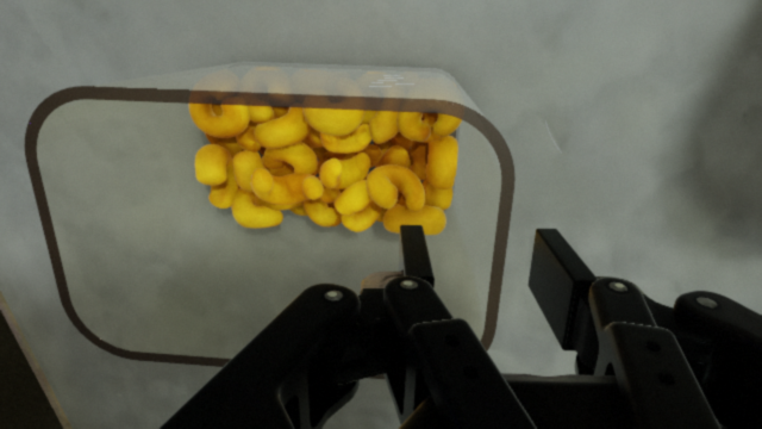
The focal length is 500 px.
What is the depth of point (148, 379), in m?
0.395
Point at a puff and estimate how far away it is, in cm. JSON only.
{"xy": [270, 134], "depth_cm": 26.2}
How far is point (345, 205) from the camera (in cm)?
27.4
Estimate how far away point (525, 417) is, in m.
0.077
